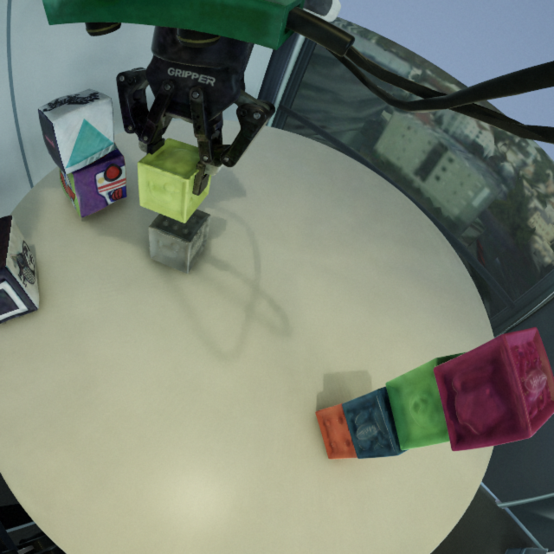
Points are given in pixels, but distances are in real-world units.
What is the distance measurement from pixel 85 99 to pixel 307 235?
37.2 centimetres

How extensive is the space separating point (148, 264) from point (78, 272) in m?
0.092

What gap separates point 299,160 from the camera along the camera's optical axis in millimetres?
586

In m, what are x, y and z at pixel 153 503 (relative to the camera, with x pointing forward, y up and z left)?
(0.169, -0.199, 0.109)

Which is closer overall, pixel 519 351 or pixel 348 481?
pixel 519 351

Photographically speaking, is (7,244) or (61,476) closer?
(61,476)

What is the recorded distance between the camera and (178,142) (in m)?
0.240

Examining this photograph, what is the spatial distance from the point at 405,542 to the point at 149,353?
0.366m

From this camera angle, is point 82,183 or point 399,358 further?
point 399,358

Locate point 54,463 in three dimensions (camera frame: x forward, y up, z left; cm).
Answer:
(15.3, -17.1, 20.3)

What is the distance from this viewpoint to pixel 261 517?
0.189 meters

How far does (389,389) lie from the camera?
0.184m

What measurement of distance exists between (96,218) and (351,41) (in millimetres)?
377

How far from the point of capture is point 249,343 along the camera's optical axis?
11.71 inches

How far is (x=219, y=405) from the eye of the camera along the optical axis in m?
0.247

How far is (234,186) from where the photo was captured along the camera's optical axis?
17.90 inches

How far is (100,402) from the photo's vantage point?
20.7 cm
